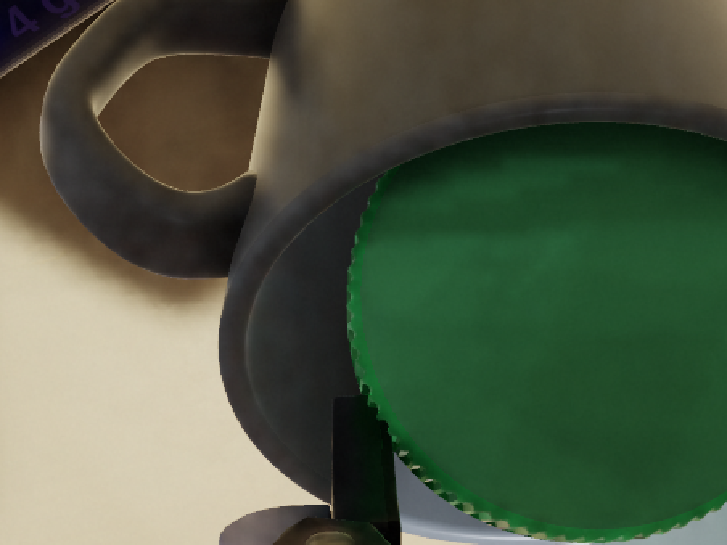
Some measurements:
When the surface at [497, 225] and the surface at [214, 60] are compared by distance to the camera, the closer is the surface at [497, 225].
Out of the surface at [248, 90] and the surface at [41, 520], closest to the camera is the surface at [248, 90].
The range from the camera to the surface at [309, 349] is 19.7 cm.
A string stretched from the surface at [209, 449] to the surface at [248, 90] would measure 11.6 cm.
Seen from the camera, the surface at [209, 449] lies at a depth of 32.9 cm.
